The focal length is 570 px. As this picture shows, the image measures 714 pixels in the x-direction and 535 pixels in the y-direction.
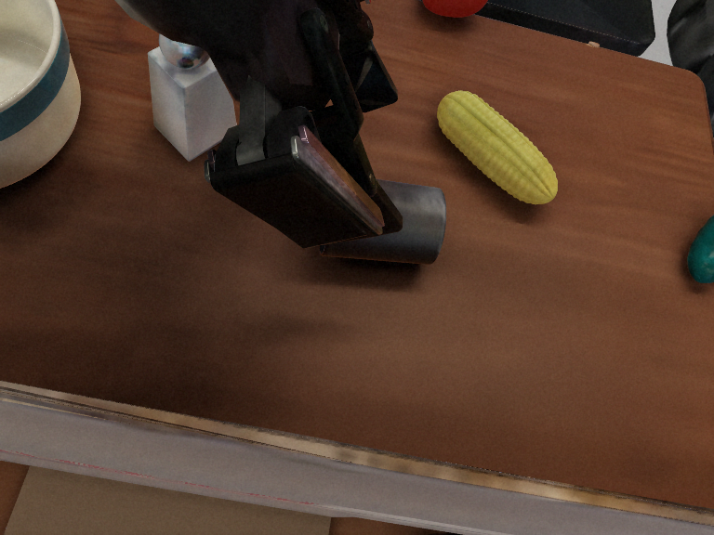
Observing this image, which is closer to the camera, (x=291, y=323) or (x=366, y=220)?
(x=366, y=220)

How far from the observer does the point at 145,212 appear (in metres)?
0.312

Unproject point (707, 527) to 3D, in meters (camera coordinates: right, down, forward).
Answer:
(0.077, 0.057, 0.124)

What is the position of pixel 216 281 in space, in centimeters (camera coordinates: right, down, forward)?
(-7.5, 0.8, 30.3)

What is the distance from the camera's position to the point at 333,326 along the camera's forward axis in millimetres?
304

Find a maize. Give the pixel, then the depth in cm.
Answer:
(481, 129), 34.1 cm

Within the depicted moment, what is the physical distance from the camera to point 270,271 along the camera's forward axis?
311 millimetres

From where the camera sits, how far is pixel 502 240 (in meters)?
0.347

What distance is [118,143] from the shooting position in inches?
12.86

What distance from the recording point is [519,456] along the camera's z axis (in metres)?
0.293

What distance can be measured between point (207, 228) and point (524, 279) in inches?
7.34

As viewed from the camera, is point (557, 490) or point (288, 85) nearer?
point (557, 490)

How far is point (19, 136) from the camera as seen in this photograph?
27.4cm

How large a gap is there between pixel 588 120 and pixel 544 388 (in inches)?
7.99

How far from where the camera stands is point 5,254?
0.288 m

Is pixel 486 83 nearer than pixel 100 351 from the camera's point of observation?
No

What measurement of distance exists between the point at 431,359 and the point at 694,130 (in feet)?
0.915

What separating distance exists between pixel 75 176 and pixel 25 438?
187mm
